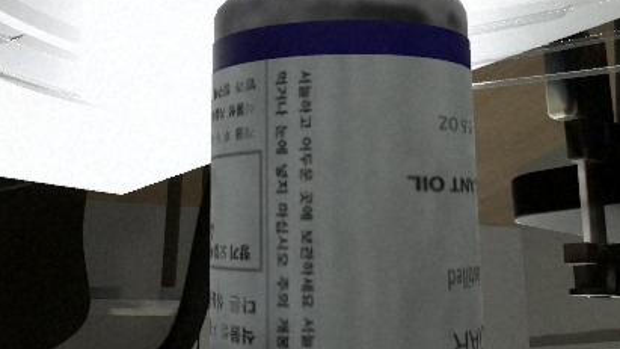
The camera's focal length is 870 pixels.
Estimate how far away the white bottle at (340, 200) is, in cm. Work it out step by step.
True size ≈ 2.2 cm
Endpoints: (211, 200), (477, 200)
Size in the image = 477 - 211 = 266 px
Distance = focal length * true size / size in the image = 870 * 2.2 / 266 = 7.2 cm
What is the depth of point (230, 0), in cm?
7.5
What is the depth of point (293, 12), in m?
0.070
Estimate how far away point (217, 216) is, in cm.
7.3
